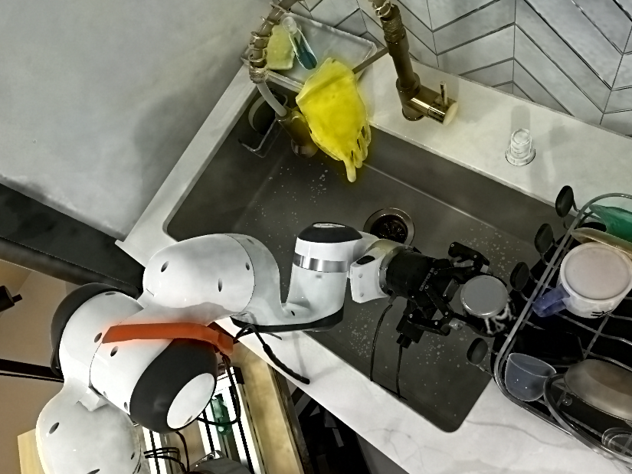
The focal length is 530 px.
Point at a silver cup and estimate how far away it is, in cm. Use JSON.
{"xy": [500, 312], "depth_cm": 67.9}
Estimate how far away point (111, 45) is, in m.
0.922
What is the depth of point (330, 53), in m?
1.094
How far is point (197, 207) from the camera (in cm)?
121.5
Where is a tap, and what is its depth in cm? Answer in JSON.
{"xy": [397, 44], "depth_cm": 80.0}
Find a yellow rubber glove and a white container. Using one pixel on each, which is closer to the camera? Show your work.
Yellow rubber glove: at (335, 81), depth ≈ 83.3 cm
White container: at (608, 279), depth ≈ 66.7 cm
Comparison: 66.7 < 83.3
Answer: white container
